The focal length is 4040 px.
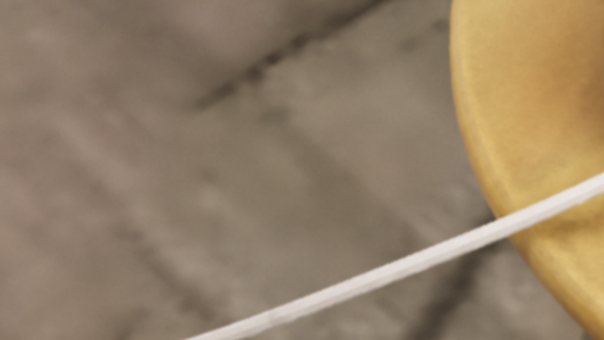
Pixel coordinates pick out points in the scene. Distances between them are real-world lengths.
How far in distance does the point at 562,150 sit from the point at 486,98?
25 millimetres

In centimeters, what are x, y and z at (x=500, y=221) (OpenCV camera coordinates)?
(4.4, 1.1, 89.7)

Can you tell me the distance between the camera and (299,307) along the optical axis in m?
0.91

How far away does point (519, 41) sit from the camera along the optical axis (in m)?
0.95

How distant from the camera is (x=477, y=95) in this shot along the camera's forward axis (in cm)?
93.7

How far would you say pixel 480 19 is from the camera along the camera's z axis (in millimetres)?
958

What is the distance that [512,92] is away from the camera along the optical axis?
93.8cm

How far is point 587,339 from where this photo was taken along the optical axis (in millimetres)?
1077

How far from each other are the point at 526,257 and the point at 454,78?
0.06 metres

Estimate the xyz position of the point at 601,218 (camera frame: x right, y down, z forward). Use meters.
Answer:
(0.067, 0.011, 0.905)

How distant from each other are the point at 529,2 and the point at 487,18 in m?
0.01

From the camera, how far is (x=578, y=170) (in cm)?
91.8

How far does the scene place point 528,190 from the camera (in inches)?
35.88

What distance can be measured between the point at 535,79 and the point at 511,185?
1.52 inches

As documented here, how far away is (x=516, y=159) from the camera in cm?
92.0

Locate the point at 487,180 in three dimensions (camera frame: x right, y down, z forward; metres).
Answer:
(0.042, 0.002, 0.918)
